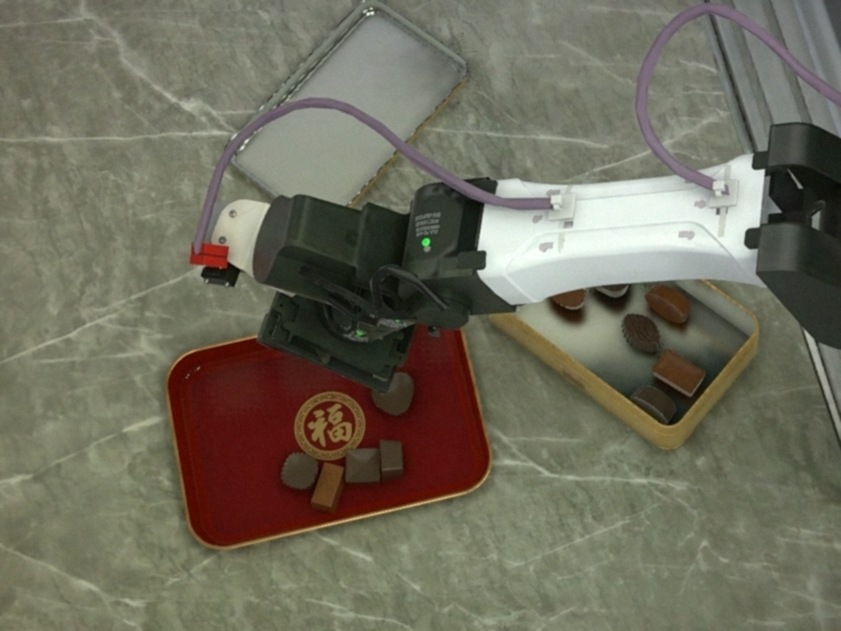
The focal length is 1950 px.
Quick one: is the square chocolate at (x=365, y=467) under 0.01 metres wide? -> no
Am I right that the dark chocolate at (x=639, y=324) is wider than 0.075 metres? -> no
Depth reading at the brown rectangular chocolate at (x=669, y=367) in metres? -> 1.50 metres
